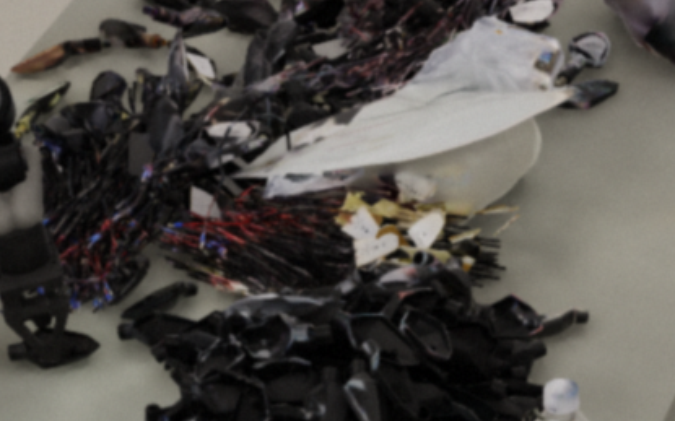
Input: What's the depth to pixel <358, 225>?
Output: approx. 4.77 m
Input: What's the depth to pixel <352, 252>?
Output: approx. 4.73 m
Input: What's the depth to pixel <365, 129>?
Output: approx. 4.95 m
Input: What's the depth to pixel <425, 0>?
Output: approx. 5.10 m
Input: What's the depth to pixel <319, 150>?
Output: approx. 4.91 m
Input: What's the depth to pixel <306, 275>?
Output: approx. 4.75 m
